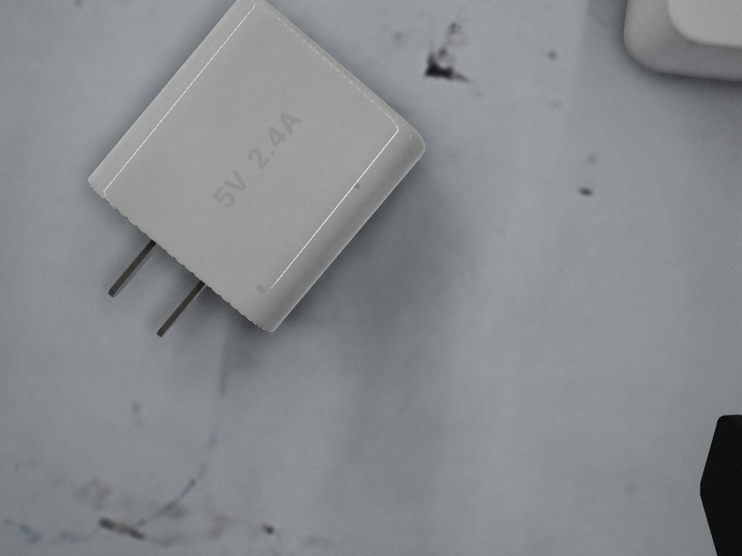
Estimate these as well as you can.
Query: Which way is the white usb wall charger at (x=230, y=193) from the fingertips, left or right, and how far?
Options: right: 20 millimeters | left: 20 millimeters
Result: left: 20 millimeters
Query: Which way should the end effector shift to line up with the point at (x=591, y=49), left or right?
Options: left | right
Result: right
Query: pointing line of jaws within 30 millimeters of the point at (x=35, y=408)
Options: Yes | No
Result: No
Query: Please tell me if, in the camera image, the end effector must shift up or down to be aimed at the point at (x=308, y=48).
Options: down | up
Result: up
Query: Find the left/right offset of the point at (x=308, y=48) relative to the tips of the gripper.
Result: left: 5 millimeters
Query: How far from the camera would you say the point at (x=35, y=408) is?
Options: 190 millimeters | 320 millimeters
Result: 190 millimeters
Query: By how much should the gripper move forward to bring its tips level with the white usb wall charger at (x=230, y=193)?
Options: 63 millimeters | 31 millimeters
Result: 63 millimeters
